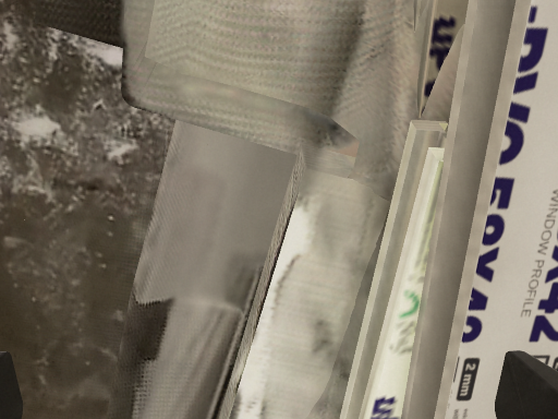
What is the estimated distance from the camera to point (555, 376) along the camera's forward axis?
0.10m

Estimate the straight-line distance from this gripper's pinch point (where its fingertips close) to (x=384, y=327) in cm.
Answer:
14.2

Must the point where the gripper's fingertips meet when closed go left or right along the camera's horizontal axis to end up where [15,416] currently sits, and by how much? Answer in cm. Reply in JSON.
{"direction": "left", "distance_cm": 4.4}

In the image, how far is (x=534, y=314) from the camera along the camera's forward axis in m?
0.19

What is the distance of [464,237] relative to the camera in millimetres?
211

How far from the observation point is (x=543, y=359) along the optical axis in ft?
0.64

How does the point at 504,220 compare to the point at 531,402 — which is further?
the point at 504,220

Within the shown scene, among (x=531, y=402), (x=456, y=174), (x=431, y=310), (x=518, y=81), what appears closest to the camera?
(x=531, y=402)

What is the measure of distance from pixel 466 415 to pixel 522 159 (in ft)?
0.29

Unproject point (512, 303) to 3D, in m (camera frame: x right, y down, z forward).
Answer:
(0.069, 0.028, 0.183)

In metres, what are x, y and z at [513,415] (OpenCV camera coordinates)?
(0.040, 0.035, 0.107)

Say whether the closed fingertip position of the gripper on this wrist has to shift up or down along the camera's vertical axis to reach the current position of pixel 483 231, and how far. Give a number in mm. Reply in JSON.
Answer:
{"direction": "up", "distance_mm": 24}

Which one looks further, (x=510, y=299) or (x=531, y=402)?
(x=510, y=299)

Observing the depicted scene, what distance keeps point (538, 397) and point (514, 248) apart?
84 millimetres

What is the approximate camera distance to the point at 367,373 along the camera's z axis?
0.931ft

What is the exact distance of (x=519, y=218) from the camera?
0.17 meters

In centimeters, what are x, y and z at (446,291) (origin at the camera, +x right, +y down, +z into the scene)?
(5.9, 2.9, 22.1)

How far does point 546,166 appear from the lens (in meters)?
0.16

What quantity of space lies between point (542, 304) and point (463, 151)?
5.2 centimetres

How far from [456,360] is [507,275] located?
3.3 cm

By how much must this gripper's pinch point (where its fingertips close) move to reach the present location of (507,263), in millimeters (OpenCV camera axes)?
(68, -15, 63)

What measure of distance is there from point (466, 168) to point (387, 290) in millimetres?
80

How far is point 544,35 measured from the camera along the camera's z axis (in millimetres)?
147

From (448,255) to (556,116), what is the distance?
70 millimetres

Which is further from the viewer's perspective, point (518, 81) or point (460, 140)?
point (460, 140)

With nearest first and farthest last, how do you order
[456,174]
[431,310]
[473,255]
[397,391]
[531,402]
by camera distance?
[531,402] → [473,255] → [456,174] → [431,310] → [397,391]

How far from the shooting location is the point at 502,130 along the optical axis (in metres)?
0.16
